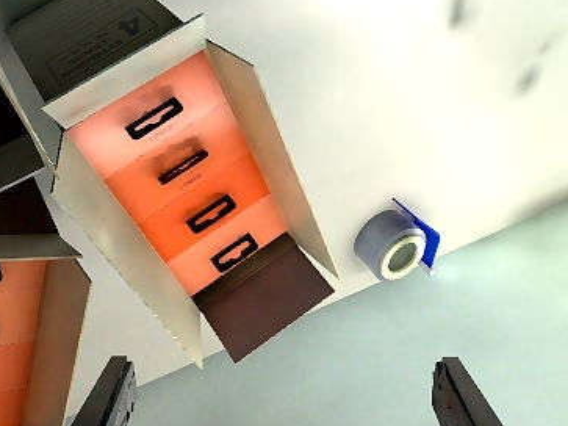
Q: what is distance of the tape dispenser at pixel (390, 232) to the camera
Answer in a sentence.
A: The depth of the tape dispenser at pixel (390, 232) is 90.3cm.
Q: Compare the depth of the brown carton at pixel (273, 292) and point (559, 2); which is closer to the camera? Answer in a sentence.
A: Between the brown carton at pixel (273, 292) and point (559, 2), the lens is nearest to the brown carton at pixel (273, 292).
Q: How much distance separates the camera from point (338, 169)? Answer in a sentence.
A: Point (338, 169) sits 83.8cm from the camera.
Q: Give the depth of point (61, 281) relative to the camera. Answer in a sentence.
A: The distance between the camera and point (61, 281) comes out to 43.3cm.
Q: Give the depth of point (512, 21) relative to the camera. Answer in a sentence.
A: Looking through the camera, point (512, 21) is about 85.4cm away.
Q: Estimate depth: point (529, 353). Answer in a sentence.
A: In camera coordinates, point (529, 353) has a depth of 93.0cm.
